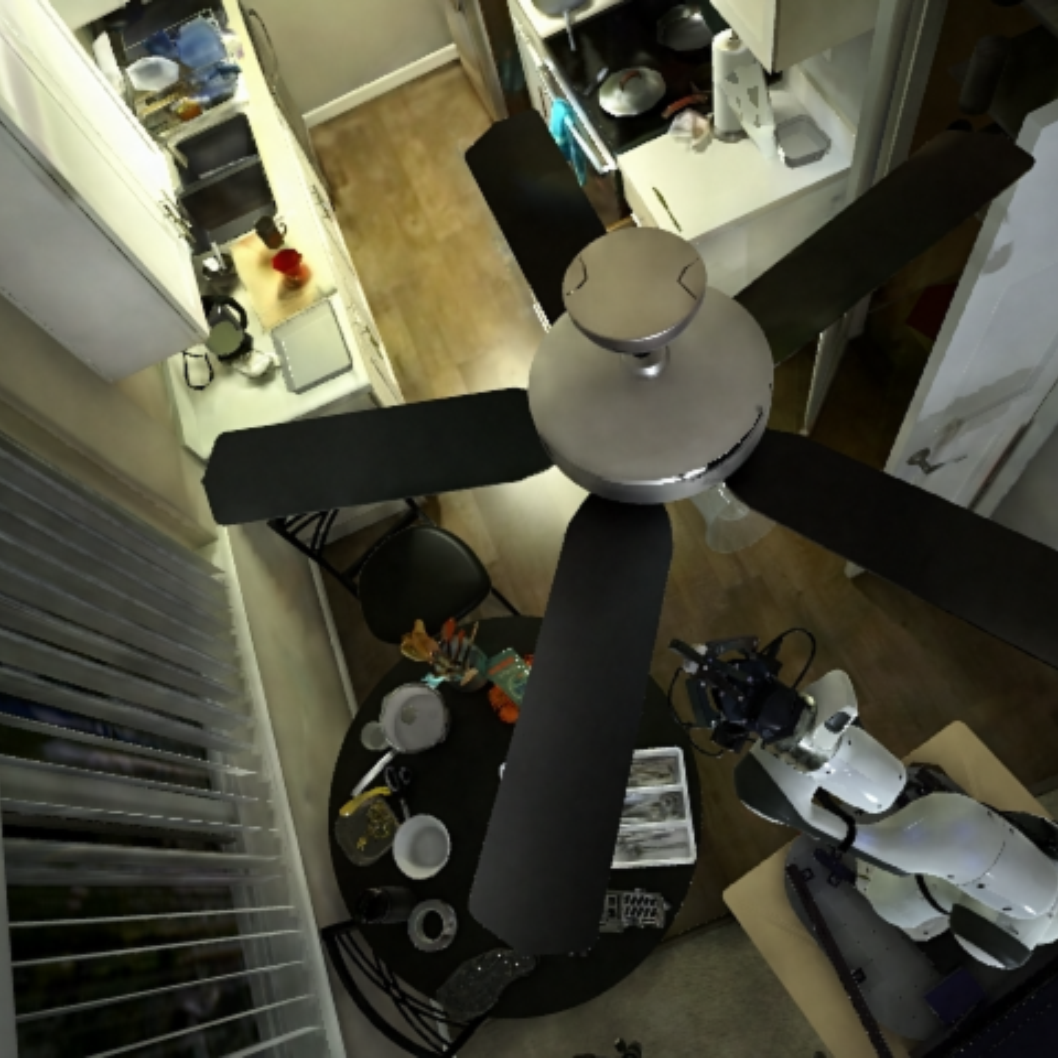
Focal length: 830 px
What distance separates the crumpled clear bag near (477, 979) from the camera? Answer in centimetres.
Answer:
~214 cm
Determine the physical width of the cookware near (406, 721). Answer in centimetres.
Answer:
~19 cm
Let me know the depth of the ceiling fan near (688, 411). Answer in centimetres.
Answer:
~95 cm
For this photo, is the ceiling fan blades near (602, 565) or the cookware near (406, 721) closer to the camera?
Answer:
the ceiling fan blades
